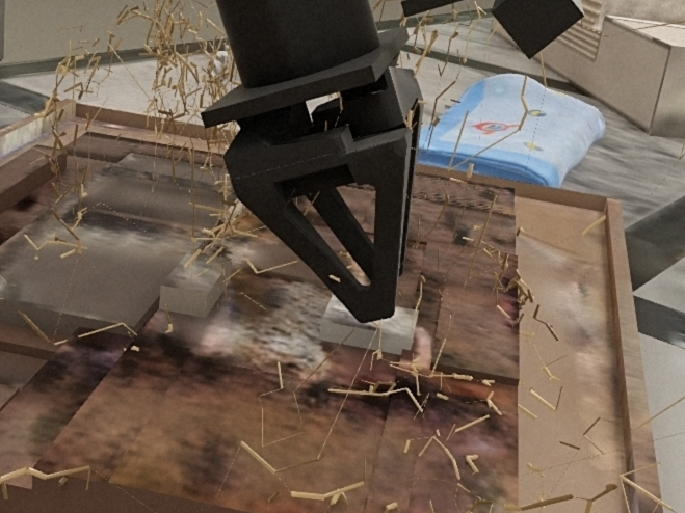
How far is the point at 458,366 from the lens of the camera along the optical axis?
438mm

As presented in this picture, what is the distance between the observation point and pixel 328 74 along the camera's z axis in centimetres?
39.2

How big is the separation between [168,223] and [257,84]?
0.171 meters

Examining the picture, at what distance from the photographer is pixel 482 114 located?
39.74 inches

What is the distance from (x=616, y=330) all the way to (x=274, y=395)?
0.827ft

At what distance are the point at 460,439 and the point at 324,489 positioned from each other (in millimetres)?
60

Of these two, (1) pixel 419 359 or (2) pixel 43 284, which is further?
(2) pixel 43 284

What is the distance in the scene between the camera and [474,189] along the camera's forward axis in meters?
0.719

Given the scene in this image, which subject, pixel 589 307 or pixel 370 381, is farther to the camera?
pixel 589 307

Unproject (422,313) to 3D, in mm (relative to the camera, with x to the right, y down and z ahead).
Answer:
(35, 25, 491)

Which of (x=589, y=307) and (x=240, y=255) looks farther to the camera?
(x=589, y=307)

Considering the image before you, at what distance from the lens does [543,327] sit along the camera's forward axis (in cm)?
59.5

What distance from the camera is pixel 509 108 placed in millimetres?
1027

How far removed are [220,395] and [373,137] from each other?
110 millimetres

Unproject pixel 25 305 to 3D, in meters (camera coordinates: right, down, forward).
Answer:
(-0.134, 0.021, 0.457)

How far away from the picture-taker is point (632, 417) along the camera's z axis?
488mm

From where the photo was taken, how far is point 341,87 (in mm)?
384
